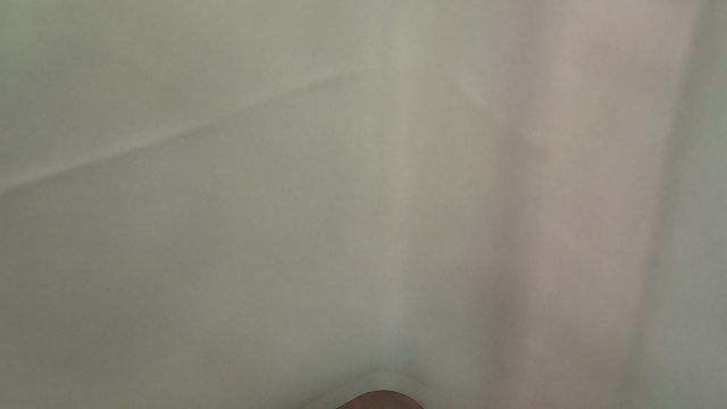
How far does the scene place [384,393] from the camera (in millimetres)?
364

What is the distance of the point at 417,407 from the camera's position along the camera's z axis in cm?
35.6

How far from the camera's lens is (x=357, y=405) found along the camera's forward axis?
1.173 feet

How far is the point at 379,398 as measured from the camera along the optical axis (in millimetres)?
361

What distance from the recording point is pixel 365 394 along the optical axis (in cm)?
36.3

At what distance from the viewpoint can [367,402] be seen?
0.359 meters

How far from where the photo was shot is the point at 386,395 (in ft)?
1.190
